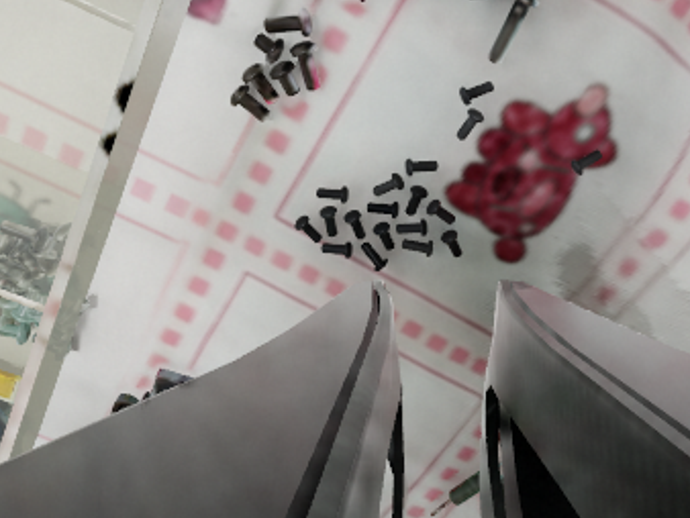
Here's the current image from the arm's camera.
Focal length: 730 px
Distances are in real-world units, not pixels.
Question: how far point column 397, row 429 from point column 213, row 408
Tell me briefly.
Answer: I get 1.6 inches.

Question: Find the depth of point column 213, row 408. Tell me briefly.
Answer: Estimated at 1.4 inches.

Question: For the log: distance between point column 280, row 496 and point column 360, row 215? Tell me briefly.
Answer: The distance is about 4.7 inches.

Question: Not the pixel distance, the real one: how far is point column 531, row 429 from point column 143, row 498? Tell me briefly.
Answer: Around 1.4 inches, point to point.

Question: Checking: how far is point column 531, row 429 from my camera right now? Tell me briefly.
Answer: Close to 2.1 inches.

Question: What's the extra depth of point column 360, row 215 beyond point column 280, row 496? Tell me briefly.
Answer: Point column 360, row 215 is 4.7 inches farther back.

